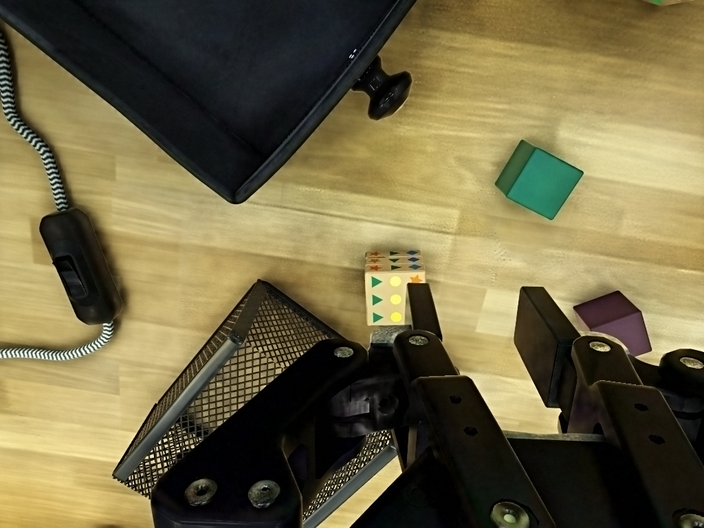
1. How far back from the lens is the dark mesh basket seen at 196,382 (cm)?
23.1
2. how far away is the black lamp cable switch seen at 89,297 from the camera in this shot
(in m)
0.266
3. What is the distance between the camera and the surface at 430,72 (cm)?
23.5
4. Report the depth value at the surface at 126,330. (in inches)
11.6
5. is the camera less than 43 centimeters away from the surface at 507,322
Yes.
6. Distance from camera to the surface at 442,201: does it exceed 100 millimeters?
Yes.
